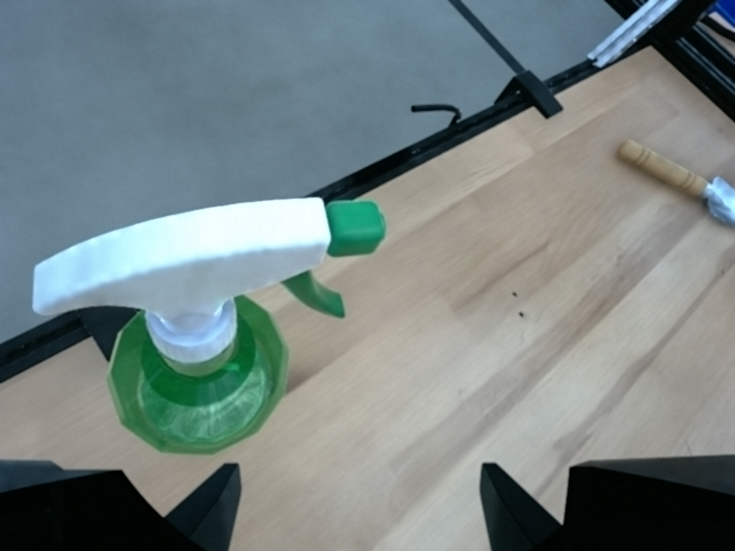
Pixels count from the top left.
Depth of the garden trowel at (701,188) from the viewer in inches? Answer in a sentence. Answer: Its depth is about 17.0 inches.
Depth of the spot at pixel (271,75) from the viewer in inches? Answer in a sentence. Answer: Its depth is about 61.6 inches.
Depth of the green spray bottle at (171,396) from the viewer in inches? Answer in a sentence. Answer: Its depth is about 7.3 inches.
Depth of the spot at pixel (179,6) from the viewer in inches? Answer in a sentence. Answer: Its depth is about 62.4 inches.
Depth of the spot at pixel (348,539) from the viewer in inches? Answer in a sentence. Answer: Its depth is about 9.5 inches.
